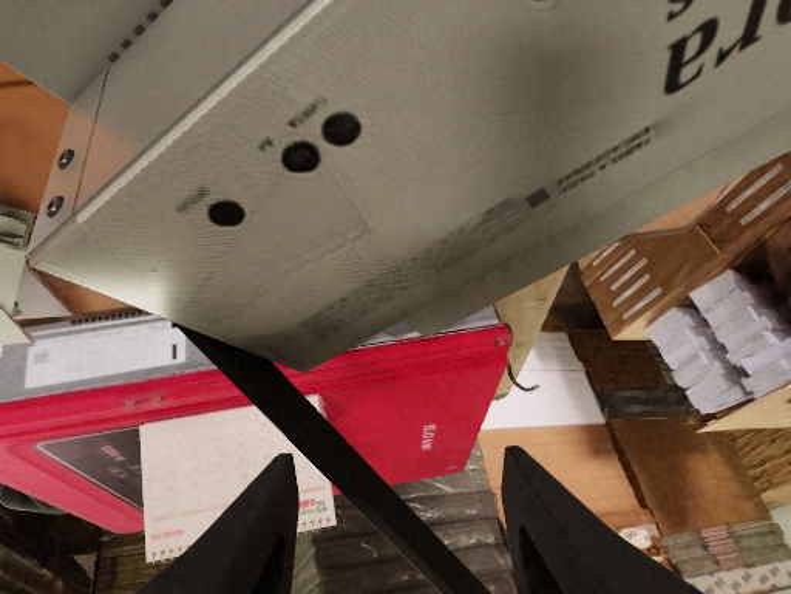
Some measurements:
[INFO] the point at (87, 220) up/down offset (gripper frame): 30 millimeters up
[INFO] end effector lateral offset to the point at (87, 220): 97 millimeters left
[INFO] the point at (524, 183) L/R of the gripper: Right
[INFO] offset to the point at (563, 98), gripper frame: 54 millimeters right, then 65 millimeters up, then 91 millimeters forward
